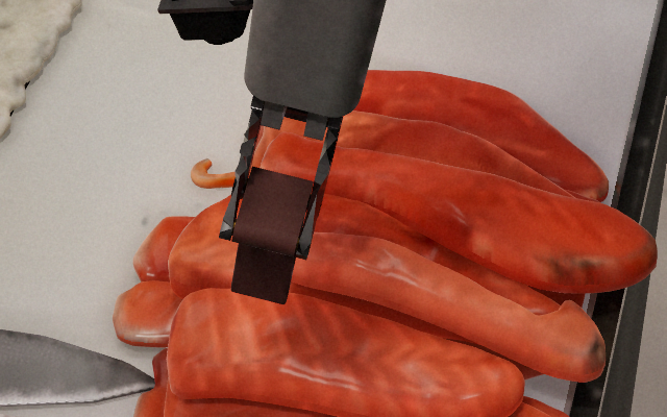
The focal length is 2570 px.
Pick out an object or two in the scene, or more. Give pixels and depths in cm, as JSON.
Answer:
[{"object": "kitchen knife", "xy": [25, 364], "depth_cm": 105.7}, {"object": "salmon fillet", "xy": [469, 221], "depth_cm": 102.9}]

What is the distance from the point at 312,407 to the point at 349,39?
218 mm

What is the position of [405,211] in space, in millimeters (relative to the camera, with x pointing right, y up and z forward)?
(29, -1, 1040)

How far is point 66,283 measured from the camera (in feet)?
3.562

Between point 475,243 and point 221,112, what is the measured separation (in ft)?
0.542

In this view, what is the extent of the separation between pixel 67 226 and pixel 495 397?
21.5 cm

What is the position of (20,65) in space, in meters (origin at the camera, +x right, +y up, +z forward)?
(-0.140, 0.064, 1.148)

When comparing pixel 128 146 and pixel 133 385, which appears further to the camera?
pixel 128 146

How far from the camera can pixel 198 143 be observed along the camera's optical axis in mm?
1131

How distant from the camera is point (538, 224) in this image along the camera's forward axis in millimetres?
1041

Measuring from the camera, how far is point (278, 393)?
3.290 feet

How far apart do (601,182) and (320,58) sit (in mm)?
286

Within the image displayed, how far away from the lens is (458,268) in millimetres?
1039

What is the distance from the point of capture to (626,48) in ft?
3.810

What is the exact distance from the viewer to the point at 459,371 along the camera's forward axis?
1006 mm

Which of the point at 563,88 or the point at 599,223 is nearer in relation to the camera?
the point at 599,223

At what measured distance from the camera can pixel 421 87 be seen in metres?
1.123
